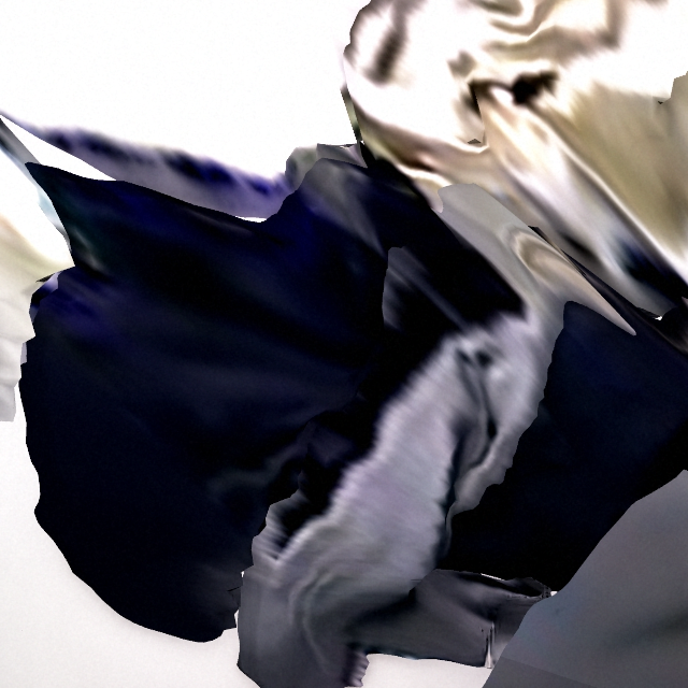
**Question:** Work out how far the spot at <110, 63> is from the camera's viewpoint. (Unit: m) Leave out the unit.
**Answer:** 2.60

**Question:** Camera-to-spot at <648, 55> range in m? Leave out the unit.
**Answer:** 2.47

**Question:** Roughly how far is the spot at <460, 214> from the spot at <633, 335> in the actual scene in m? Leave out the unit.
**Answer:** 0.26

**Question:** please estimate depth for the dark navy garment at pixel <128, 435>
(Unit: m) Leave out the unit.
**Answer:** 2.41

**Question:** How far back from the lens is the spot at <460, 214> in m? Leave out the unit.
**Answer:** 2.53

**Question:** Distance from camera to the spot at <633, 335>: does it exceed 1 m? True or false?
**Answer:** true

